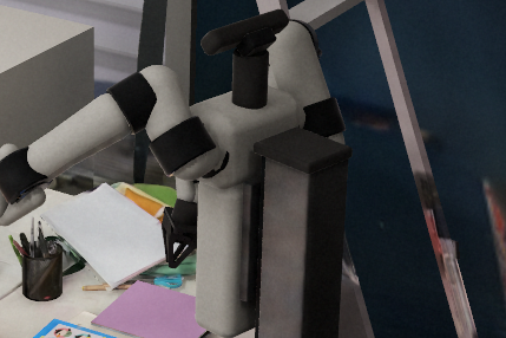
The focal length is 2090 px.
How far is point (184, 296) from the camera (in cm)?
406.2
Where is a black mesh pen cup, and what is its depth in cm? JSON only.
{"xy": [38, 287], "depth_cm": 407.5}
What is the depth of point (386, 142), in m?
5.031
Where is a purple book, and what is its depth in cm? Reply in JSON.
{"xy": [166, 317], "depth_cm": 399.5}
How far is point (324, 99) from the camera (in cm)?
360.2
